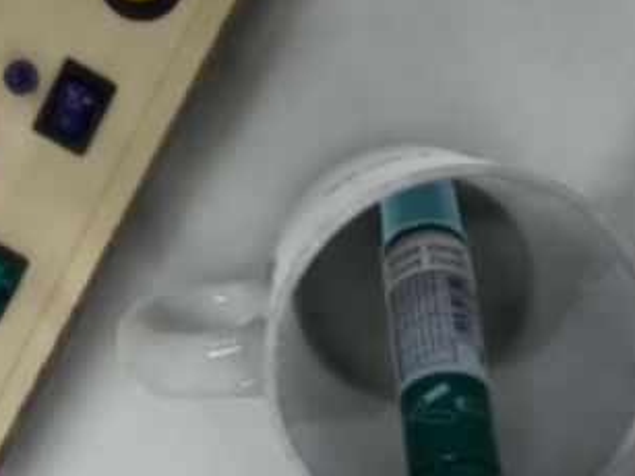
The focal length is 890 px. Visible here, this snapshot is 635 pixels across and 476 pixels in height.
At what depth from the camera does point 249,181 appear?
0.892 feet

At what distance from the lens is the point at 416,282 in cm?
21.6

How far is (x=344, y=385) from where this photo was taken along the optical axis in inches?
10.35

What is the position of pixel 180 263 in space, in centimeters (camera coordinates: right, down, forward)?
(-4.2, 0.8, 27.5)

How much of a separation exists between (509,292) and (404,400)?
0.279 feet

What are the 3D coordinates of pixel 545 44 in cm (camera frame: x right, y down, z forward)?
(6.5, -5.5, 26.8)

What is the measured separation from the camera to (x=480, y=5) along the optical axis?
10.49 inches

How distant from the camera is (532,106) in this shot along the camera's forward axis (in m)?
0.271

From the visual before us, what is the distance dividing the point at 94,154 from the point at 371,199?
0.096 meters

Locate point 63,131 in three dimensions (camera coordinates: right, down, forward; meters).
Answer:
(-0.068, -0.028, 0.237)

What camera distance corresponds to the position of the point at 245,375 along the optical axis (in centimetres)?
19.2

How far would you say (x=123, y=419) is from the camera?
28.1 cm

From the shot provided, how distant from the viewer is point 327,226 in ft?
0.582

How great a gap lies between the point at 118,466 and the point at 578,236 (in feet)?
0.538

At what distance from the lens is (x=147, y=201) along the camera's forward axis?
27.2 centimetres
